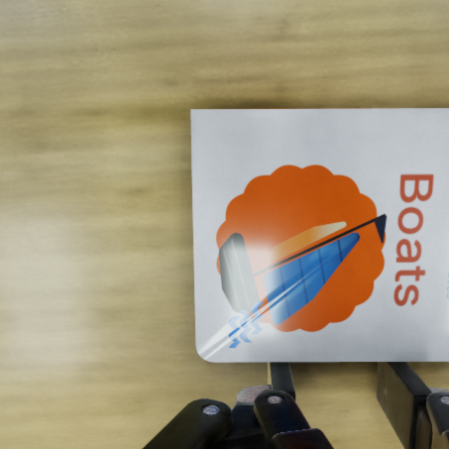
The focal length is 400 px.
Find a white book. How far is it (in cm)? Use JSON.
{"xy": [332, 265], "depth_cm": 14.2}
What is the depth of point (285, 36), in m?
0.143
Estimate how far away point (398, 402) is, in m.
0.138
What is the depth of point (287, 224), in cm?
13.9
